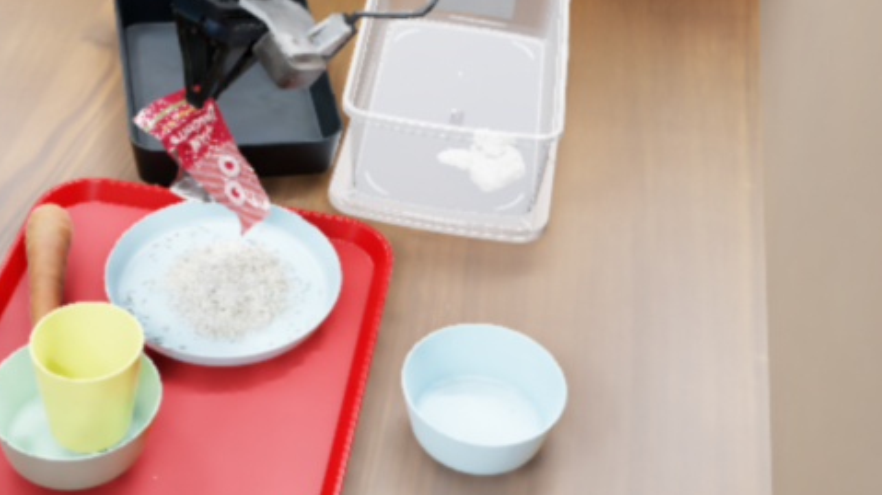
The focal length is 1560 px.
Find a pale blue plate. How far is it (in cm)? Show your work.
Pixel: (299, 247)
Opposite edges: (105, 279), (340, 289)
Size in the image = √((340 - 105)² + (289 - 279)²) = 235 px
Actual size ≈ 18.5 cm
Depth = focal length × actual size / size in the image = 1560 × 18.5 / 235 = 122.8 cm
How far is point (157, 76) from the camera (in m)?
1.480
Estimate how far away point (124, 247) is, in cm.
125.2
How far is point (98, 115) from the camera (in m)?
1.427
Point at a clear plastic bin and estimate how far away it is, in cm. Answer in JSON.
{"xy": [494, 80], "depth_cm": 151.3}
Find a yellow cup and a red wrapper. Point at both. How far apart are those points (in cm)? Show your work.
Yellow cup: pixel (102, 383), depth ≈ 104.0 cm
Red wrapper: pixel (181, 122), depth ≈ 122.7 cm
Offset across the image ≈ 16.8 cm
Depth offset = 122.7 - 104.0 = 18.7 cm
Straight-line distance = √(offset across the image² + depth offset²) = √(16.8² + 18.7²) = 25.1 cm
